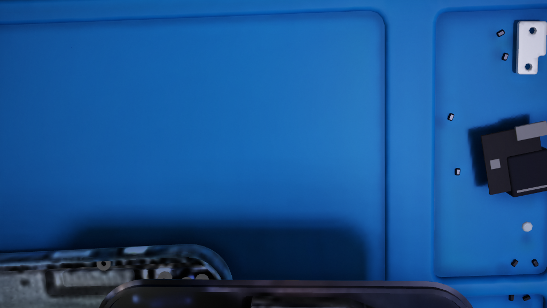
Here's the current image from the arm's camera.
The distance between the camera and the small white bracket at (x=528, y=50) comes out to 12.9 centimeters.
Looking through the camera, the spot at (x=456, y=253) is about 14.0 centimeters away.
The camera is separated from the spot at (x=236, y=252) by 13.9 centimeters.
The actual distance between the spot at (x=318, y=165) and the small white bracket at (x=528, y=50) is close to 5.0 centimeters.
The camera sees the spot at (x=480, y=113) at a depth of 13.4 centimeters.
